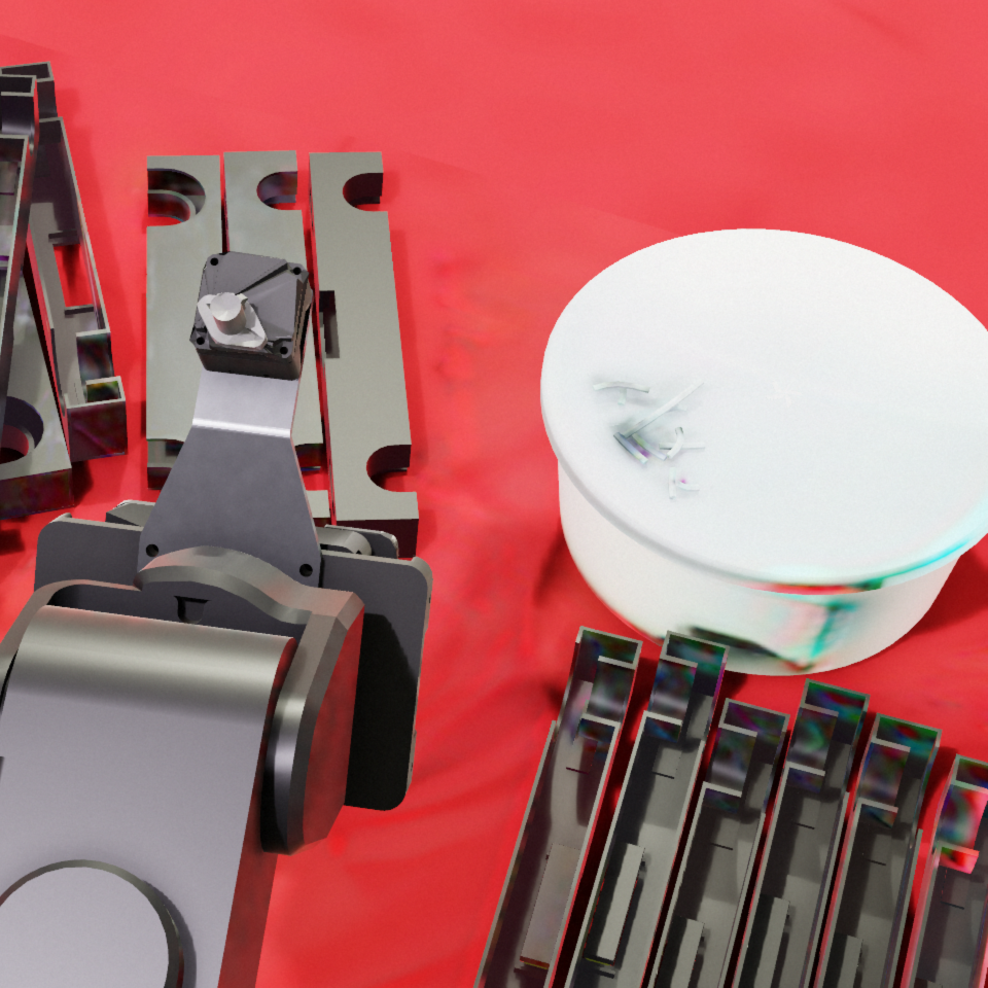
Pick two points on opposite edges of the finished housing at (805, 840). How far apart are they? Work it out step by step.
Physical size ≈ 2.2 cm
Endpoints: (768, 832), (837, 848)
Apparent size = √((837 − 768)² + (848 − 832)²) = 71 px
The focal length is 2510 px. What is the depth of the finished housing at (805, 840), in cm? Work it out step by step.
Distance = focal length × physical size ÷ apparent size = 2510 × 2.2 ÷ 71 = 77.8 cm
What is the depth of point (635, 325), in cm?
87.4
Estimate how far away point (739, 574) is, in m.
0.80
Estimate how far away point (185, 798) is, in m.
0.54
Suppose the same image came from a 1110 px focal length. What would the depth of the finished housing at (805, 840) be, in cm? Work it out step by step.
Distance = focal length × physical size ÷ apparent size = 1110 × 2.2 ÷ 71 = 34.4 cm
